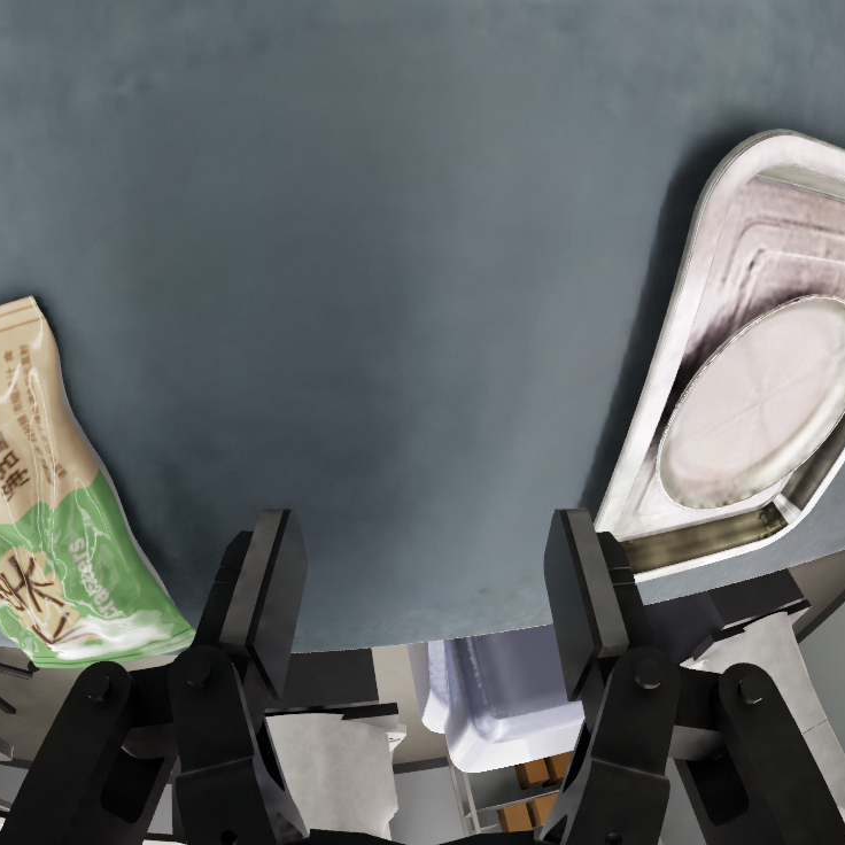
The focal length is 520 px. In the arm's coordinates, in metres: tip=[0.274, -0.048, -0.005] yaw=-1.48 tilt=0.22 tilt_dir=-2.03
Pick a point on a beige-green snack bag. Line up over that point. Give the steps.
Beige-green snack bag: at (39, 505)
Spot straight below the gripper: (383, 352)
Error right in the picture ≈ -0.134 m
Error up in the picture ≈ -0.027 m
Picture right, in the arm's axes = (cos(yaw), sin(yaw)) = (cos(-1.48), sin(-1.48)) = (0.091, -0.996)
Picture up, in the arm's axes = (-sin(yaw), cos(yaw)) = (0.996, 0.091)
Move = error right * picture right + error up * picture up = -0.134 * (0.091, -0.996) + (-0.027) * (0.996, 0.091) = (-0.039, 0.131) m
Goal = tip + move = (0.274, -0.048) + (-0.039, 0.131) = (0.235, 0.083) m
Distance to move = sqrt((-0.039)^2 + 0.131^2) = 0.137 m
Lined up before the move (within 0.02 m)? 0.137 >= 0.02, so no
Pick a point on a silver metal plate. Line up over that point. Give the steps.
Silver metal plate: at (752, 441)
Spot straight below the gripper: (383, 352)
Error right in the picture ≈ 0.190 m
Error up in the picture ≈ -0.070 m
Picture right, in the arm's axes = (cos(yaw), sin(yaw)) = (cos(-1.48), sin(-1.48)) = (0.091, -0.996)
Picture up, in the arm's axes = (-sin(yaw), cos(yaw)) = (0.996, 0.091)
Move = error right * picture right + error up * picture up = 0.190 * (0.091, -0.996) + (-0.070) * (0.996, 0.091) = (-0.052, -0.196) m
Goal = tip + move = (0.274, -0.048) + (-0.052, -0.196) = (0.222, -0.244) m
Distance to move = sqrt((-0.052)^2 + (-0.196)^2) = 0.203 m
Lined up before the move (within 0.02 m)? 0.203 >= 0.02, so no
